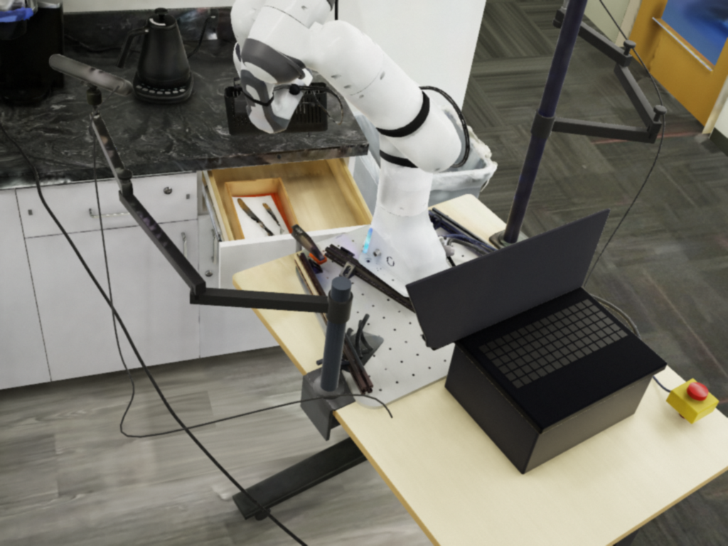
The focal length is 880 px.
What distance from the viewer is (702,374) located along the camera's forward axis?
10.154 feet

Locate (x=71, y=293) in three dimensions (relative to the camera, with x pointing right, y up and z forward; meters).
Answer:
(-0.807, -0.056, 2.422)

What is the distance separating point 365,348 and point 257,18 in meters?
0.671

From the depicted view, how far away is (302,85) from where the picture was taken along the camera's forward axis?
194.2 cm

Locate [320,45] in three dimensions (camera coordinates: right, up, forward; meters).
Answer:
(-0.075, 0.395, 1.523)

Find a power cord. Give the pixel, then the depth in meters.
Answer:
(81,259), 2.105 meters

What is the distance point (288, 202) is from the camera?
229.3cm

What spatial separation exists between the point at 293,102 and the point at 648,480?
106.9 cm

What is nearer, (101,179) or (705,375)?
(101,179)

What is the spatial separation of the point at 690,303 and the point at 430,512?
2185mm

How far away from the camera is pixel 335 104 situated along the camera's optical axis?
8.215ft

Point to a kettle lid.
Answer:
(160, 18)

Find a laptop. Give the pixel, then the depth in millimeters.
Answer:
[490, 308], 1614 millimeters

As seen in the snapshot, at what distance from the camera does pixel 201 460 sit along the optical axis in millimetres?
2592

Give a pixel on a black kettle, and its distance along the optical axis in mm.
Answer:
(166, 68), 2373 mm

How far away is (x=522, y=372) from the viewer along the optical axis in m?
1.576

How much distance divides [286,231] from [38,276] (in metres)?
0.682

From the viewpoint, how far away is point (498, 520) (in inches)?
60.02

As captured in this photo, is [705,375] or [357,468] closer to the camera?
[357,468]

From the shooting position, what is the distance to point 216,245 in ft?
7.955

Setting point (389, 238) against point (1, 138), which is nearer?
point (389, 238)

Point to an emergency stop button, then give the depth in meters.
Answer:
[693,402], 1.701 meters
